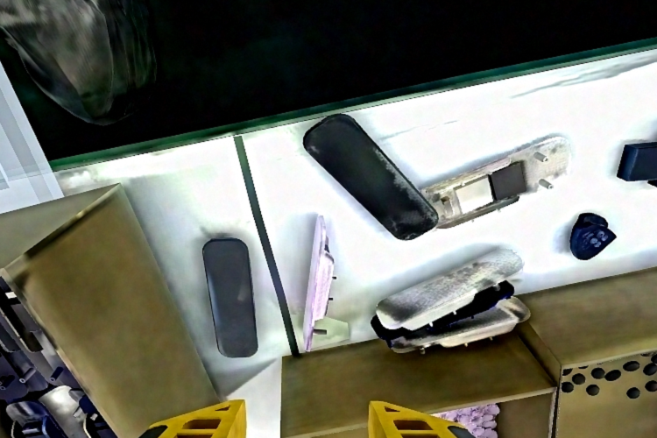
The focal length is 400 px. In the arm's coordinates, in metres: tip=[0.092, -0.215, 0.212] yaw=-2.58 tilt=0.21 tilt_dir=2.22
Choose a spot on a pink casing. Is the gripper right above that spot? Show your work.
Pink casing: pixel (321, 271)
Going straight down, the gripper lands at: (303, 246)
Offset right in the image ~ 0.011 m
Offset up in the image ~ -0.002 m
Image right, in the arm's axes = (cos(yaw), sin(yaw)) = (cos(-2.58), sin(-2.58)) = (-0.846, -0.533)
Image up, in the arm's axes = (-sin(yaw), cos(yaw)) = (0.533, -0.846)
Move = offset right * image right + offset up * image up = 0.011 * (-0.846, -0.533) + (-0.002) * (0.533, -0.846) = (-0.010, -0.004) m
New position = tip + move = (0.092, -0.215) + (-0.010, -0.004) = (0.082, -0.219) m
Length of the move = sqrt((-0.010)**2 + (-0.004)**2) = 0.011 m
Lined up (within 0.02 m)? 0.011 < 0.02, so yes
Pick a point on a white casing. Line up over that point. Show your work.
White casing: pixel (437, 299)
Going straight down, the gripper lands at: (303, 246)
Offset right in the image ~ 0.090 m
Offset up in the image ~ -0.028 m
Image right, in the arm's axes = (cos(yaw), sin(yaw)) = (cos(-2.58), sin(-2.58)) = (-0.846, -0.533)
Image up, in the arm's axes = (-sin(yaw), cos(yaw)) = (0.533, -0.846)
Move = offset right * image right + offset up * image up = 0.090 * (-0.846, -0.533) + (-0.028) * (0.533, -0.846) = (-0.091, -0.024) m
New position = tip + move = (0.092, -0.215) + (-0.091, -0.024) = (0.001, -0.239) m
Length of the move = sqrt((-0.091)**2 + (-0.024)**2) = 0.094 m
Lined up to begin with (within 0.02 m)? 0.094 >= 0.02, so no
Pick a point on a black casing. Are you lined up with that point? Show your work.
Black casing: pixel (406, 212)
Going straight down, the gripper lands at: (303, 246)
Offset right in the image ~ 0.065 m
Offset up in the image ~ 0.031 m
Image right, in the arm's axes = (cos(yaw), sin(yaw)) = (cos(-2.58), sin(-2.58)) = (-0.846, -0.533)
Image up, in the arm's axes = (-sin(yaw), cos(yaw)) = (0.533, -0.846)
Move = offset right * image right + offset up * image up = 0.065 * (-0.846, -0.533) + 0.031 * (0.533, -0.846) = (-0.038, -0.061) m
New position = tip + move = (0.092, -0.215) + (-0.038, -0.061) = (0.054, -0.276) m
Length of the move = sqrt((-0.038)**2 + (-0.061)**2) = 0.072 m
Lined up (within 0.02 m)? 0.072 >= 0.02, so no
